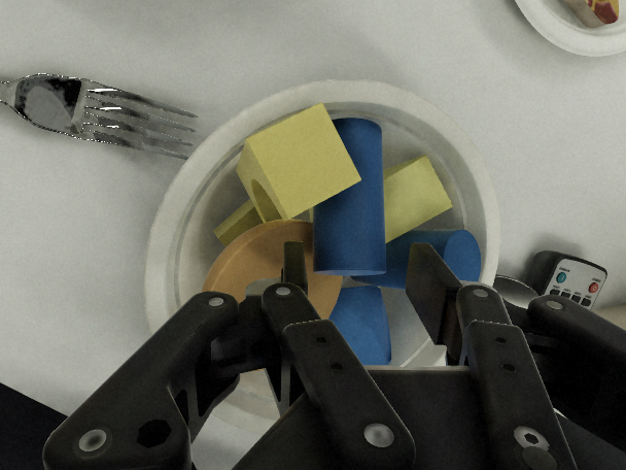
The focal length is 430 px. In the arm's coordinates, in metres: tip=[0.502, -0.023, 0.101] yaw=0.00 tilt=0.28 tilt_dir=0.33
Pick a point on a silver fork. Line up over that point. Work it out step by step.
Silver fork: at (59, 114)
Where the gripper would land: (334, 246)
Offset right in the picture ≈ -0.110 m
Offset up in the picture ≈ 0.053 m
Picture right, in the arm's axes = (cos(yaw), sin(yaw)) = (cos(0.00), sin(0.00)) = (1.000, 0.000)
Picture up, in the arm's axes = (-sin(yaw), cos(yaw)) = (0.000, 1.000)
Move = offset right * picture right + offset up * picture up = -0.110 * (1.000, 0.000) + 0.053 * (0.000, 1.000) = (-0.110, 0.053) m
New position = tip + move = (0.502, -0.023) + (-0.110, 0.053) = (0.392, 0.030) m
Distance to move = sqrt((-0.110)^2 + 0.053^2) = 0.122 m
Lined up before the move (within 0.02 m)? 0.122 >= 0.02, so no
